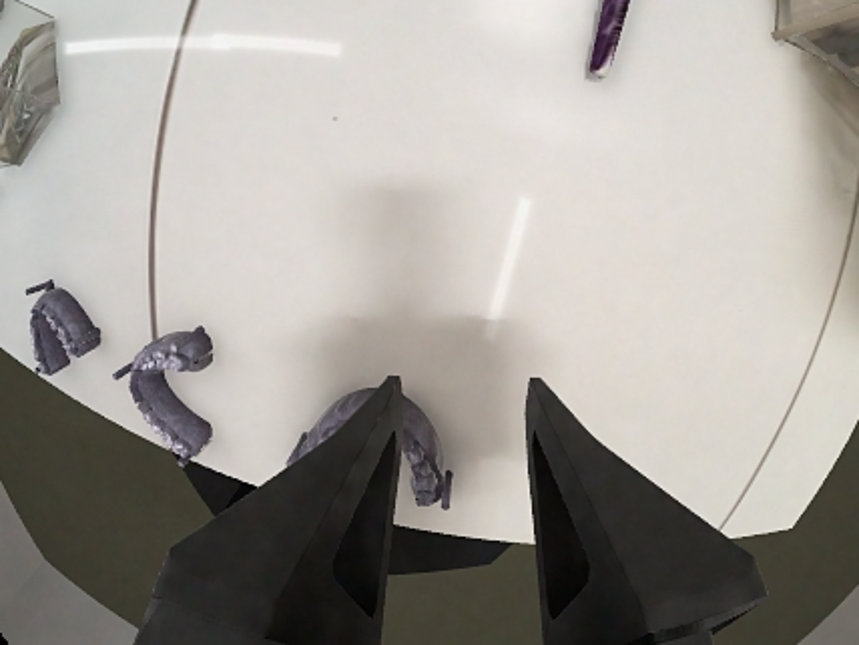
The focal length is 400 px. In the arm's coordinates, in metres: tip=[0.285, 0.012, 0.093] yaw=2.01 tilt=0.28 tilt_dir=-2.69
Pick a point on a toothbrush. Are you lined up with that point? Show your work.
Toothbrush: at (619, 9)
Where the gripper would land: (466, 312)
Error right in the picture ≈ 0.063 m
Error up in the picture ≈ 0.138 m
Picture right, in the arm's axes = (cos(yaw), sin(yaw)) = (cos(2.01), sin(2.01)) = (-0.425, 0.905)
Picture up, in the arm's axes = (-sin(yaw), cos(yaw)) = (-0.905, -0.425)
Move = error right × picture right + error up × picture up = 0.063 × (-0.425, 0.905) + 0.138 × (-0.905, -0.425) = (-0.152, -0.002) m
Goal = tip + move = (0.285, 0.012) + (-0.152, -0.002) = (0.133, 0.010) m
Distance to move = √((-0.152)² + (-0.002)²) = 0.152 m
Lined up (within 0.02 m)? 0.152 ≥ 0.02, so no
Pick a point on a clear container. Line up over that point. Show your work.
Clear container: at (51, 113)
Where the gripper would land: (466, 312)
Error right in the picture ≈ -0.278 m
Error up in the picture ≈ 0.128 m
Picture right, in the arm's axes = (cos(yaw), sin(yaw)) = (cos(2.01), sin(2.01)) = (-0.425, 0.905)
Picture up, in the arm's axes = (-sin(yaw), cos(yaw)) = (-0.905, -0.425)
Move = error right × picture right + error up × picture up = -0.278 × (-0.425, 0.905) + 0.128 × (-0.905, -0.425) = (0.002, -0.306) m
Goal = tip + move = (0.285, 0.012) + (0.002, -0.306) = (0.287, -0.294) m
Distance to move = √(0.002² + (-0.306)²) = 0.306 m
Lined up before the move (within 0.02 m)? 0.306 ≥ 0.02, so no
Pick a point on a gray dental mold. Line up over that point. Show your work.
Gray dental mold: at (77, 334)
Where the gripper would land: (466, 312)
Error right in the picture ≈ -0.249 m
Error up in the picture ≈ -0.019 m
Picture right, in the arm's axes = (cos(yaw), sin(yaw)) = (cos(2.01), sin(2.01)) = (-0.425, 0.905)
Picture up, in the arm's axes = (-sin(yaw), cos(yaw)) = (-0.905, -0.425)
Move = error right × picture right + error up × picture up = -0.249 × (-0.425, 0.905) + (-0.019) × (-0.905, -0.425) = (0.123, -0.217) m
Goal = tip + move = (0.285, 0.012) + (0.123, -0.217) = (0.408, -0.205) m
Distance to move = √(0.123² + (-0.217)²) = 0.249 m
Lined up before the move (within 0.02 m)? 0.249 ≥ 0.02, so no
